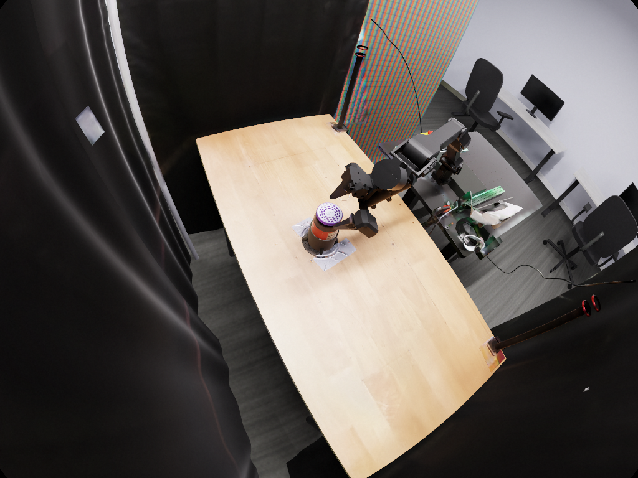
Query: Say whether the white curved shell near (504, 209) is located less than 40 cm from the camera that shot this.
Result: no
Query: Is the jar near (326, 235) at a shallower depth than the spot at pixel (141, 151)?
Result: yes
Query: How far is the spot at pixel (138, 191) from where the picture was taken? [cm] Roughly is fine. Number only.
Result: 70
